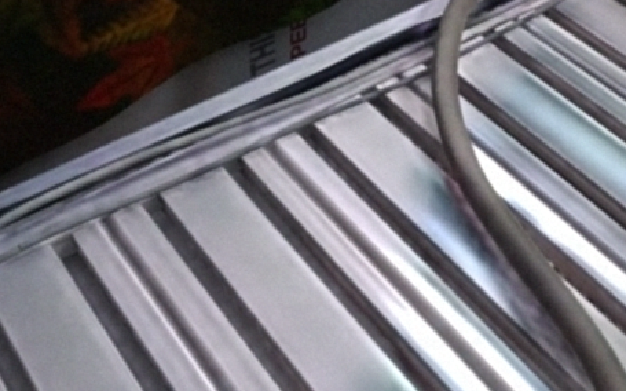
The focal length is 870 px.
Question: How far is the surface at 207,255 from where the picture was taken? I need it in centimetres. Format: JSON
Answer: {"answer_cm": 35.3}

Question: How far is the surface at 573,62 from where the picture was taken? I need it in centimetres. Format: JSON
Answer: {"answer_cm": 43.9}

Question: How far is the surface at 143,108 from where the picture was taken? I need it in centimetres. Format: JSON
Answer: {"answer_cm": 88.5}

